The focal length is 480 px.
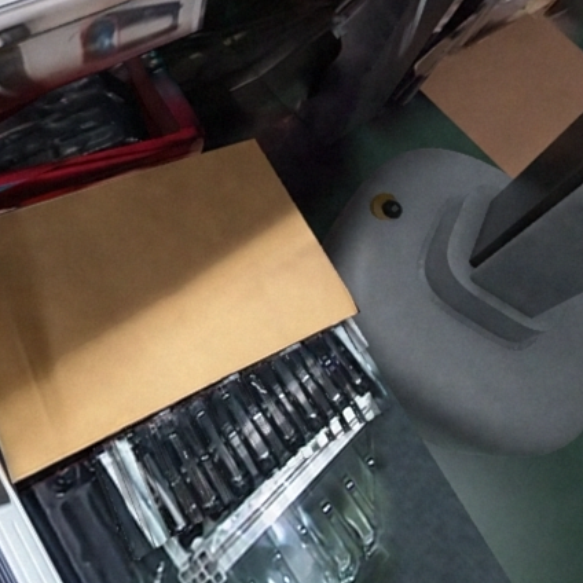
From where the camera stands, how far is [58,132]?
2.380 feet

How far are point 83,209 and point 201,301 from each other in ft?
0.71

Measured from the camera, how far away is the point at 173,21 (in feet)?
1.39

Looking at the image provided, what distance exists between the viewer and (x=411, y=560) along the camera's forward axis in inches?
26.73

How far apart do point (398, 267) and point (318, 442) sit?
356 mm

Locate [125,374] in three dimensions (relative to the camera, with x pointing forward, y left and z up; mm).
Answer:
(610, 213, -103)

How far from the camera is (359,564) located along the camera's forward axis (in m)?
0.66

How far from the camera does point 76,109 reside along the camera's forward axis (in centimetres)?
75.0

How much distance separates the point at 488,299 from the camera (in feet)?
2.72

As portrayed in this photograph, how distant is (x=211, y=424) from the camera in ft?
2.07

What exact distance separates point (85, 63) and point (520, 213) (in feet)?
1.99

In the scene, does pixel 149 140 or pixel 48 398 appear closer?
pixel 48 398

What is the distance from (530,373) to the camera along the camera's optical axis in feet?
2.95

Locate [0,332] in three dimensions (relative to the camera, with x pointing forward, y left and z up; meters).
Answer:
(0.576, 0.364, -0.050)

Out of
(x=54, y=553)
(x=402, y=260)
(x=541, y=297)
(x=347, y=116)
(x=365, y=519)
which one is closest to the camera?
(x=54, y=553)

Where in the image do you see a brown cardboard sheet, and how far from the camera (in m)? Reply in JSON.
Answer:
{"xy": [150, 285], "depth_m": 0.654}

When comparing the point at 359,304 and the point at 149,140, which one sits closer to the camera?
the point at 149,140

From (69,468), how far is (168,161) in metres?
0.48
